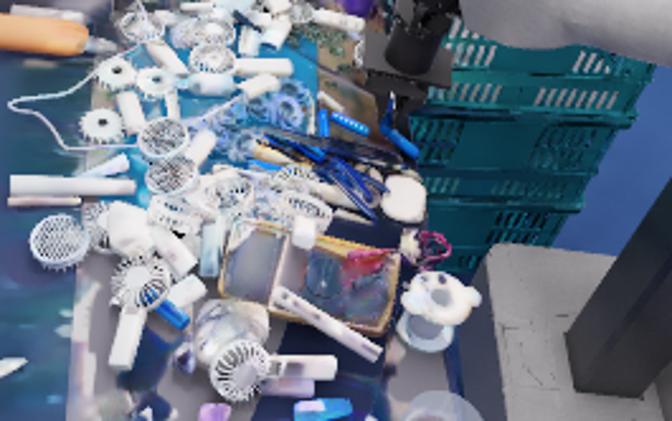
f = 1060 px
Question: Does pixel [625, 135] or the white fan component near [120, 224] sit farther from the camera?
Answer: That would be pixel [625, 135].

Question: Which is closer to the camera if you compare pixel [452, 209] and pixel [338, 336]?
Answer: That's pixel [338, 336].

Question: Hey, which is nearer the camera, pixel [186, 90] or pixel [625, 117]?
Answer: That's pixel [186, 90].

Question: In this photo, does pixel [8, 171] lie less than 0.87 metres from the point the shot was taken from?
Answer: no

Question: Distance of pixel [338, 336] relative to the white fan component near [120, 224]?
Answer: I get 0.27 metres.

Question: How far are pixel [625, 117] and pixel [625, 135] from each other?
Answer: Approximately 0.75 metres.

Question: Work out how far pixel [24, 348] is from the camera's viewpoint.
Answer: 1.06 metres or so.

